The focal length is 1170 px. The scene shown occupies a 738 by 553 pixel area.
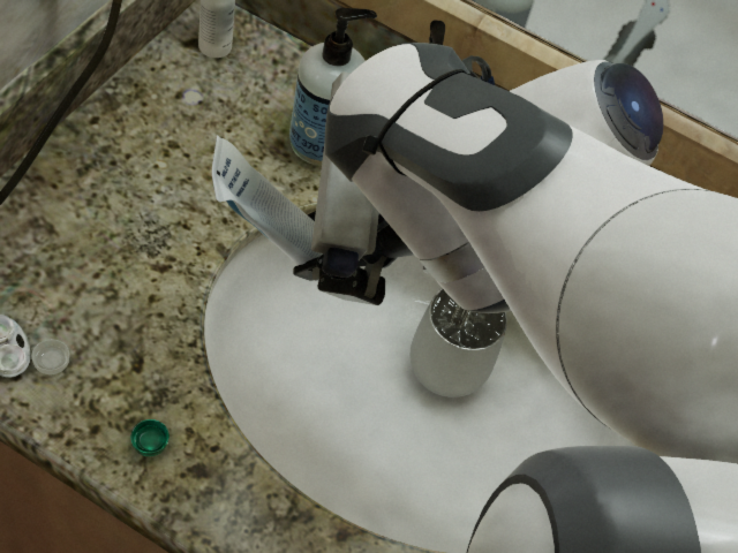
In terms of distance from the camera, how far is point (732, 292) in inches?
15.54

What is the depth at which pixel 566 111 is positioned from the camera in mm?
726

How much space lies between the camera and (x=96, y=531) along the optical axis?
44.75 inches

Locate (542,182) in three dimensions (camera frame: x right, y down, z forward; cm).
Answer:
(7.7, -4.2, 51.9)

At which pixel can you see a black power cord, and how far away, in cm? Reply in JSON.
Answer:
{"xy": [70, 96], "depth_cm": 100.0}

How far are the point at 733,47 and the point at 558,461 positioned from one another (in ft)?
2.512

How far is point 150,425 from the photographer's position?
991mm

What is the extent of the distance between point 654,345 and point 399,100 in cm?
27.7

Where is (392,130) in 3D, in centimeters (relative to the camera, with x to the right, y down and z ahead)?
(1.3, -7.9, 62.9)

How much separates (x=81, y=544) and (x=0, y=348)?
0.923 ft

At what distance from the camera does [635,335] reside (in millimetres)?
424

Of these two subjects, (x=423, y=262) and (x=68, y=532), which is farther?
(x=68, y=532)

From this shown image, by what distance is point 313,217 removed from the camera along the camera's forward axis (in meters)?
0.990

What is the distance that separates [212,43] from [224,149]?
369mm

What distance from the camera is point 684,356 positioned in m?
0.399

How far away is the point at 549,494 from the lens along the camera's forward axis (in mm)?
347

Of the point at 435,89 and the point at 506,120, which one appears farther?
the point at 435,89

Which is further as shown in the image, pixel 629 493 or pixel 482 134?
pixel 482 134
